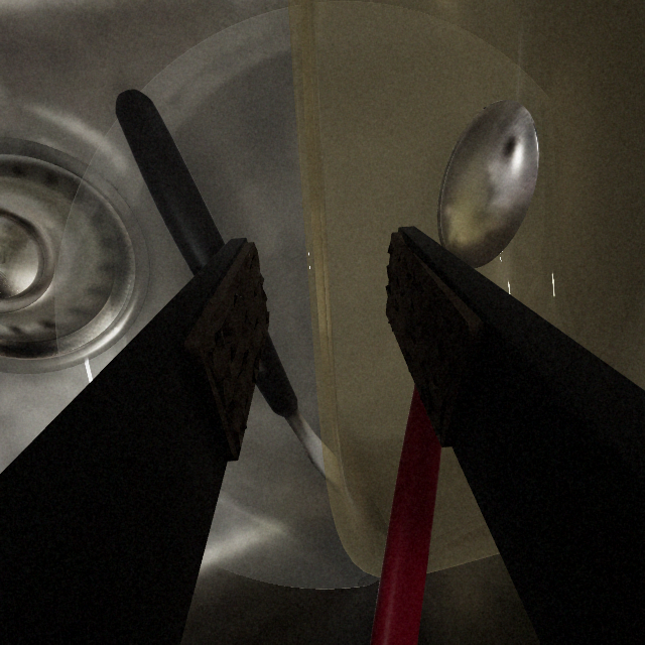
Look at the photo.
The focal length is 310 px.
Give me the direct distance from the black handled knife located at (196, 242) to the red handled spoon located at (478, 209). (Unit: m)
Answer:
0.106 m
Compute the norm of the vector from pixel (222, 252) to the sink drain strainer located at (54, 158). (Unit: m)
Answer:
0.097 m
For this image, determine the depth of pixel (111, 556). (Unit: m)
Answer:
0.024 m
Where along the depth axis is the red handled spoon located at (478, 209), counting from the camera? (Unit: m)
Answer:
0.121 m
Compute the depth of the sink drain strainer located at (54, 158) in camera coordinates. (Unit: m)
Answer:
0.111 m
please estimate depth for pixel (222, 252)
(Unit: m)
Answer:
0.068 m
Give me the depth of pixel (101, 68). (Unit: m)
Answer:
0.112 m
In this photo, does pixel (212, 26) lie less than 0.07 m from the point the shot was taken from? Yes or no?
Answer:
No
